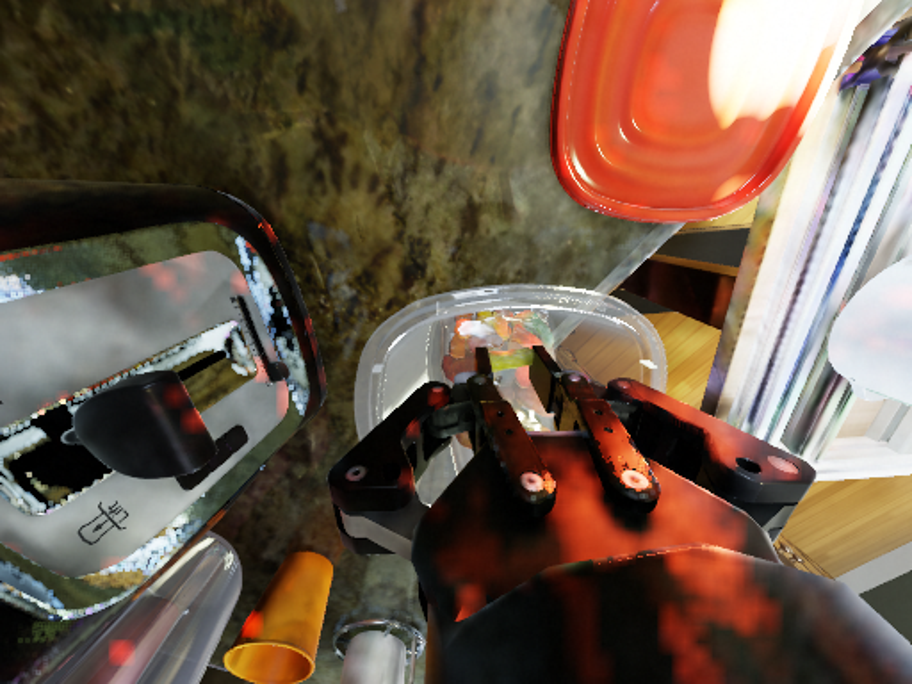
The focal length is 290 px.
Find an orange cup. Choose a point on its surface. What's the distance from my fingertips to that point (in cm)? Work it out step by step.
Where the fingertips would meet: pixel (508, 361), depth ≈ 17.1 cm
Orange cup: pixel (266, 656), depth ≈ 29.2 cm
Forward = object depth - fingertip depth = 29.2 - 17.1 = 12.1 cm
Right of the fingertips ≈ -22.3 cm
Down from the fingertips ≈ 30.8 cm
Total distance = √(forward² + right² + down²) = √(12.1² + (-22.3)² + 30.8²) = 39.9 cm
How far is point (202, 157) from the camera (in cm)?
18.3
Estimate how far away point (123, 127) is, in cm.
17.6
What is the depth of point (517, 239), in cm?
20.6
